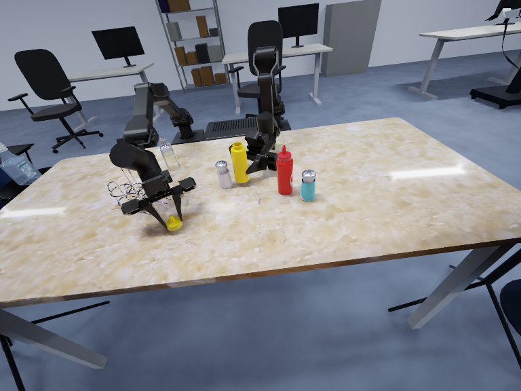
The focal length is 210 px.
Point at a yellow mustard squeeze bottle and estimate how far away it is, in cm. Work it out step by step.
Pixel: (237, 148)
Endpoints: (237, 142), (242, 183)
Apparent span = √((242 − 237)² + (183 − 142)²) = 41 px
True span ≈ 13.1 cm
Distance from the camera = focal length × true span ÷ apparent span = 210 × 13.1 ÷ 41 = 67.1 cm
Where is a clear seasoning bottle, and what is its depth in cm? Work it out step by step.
Pixel: (171, 168)
Endpoints: (164, 143), (175, 170)
Apparent span = √((175 − 164)² + (170 − 143)²) = 29 px
True span ≈ 10.9 cm
Distance from the camera = focal length × true span ÷ apparent span = 210 × 10.9 ÷ 29 = 78.9 cm
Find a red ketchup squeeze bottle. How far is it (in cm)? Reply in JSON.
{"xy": [283, 189], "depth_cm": 63.0}
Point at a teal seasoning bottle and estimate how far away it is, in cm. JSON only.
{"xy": [308, 189], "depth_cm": 58.8}
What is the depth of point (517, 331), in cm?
93.0
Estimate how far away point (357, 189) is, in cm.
63.7
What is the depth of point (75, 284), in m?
0.482
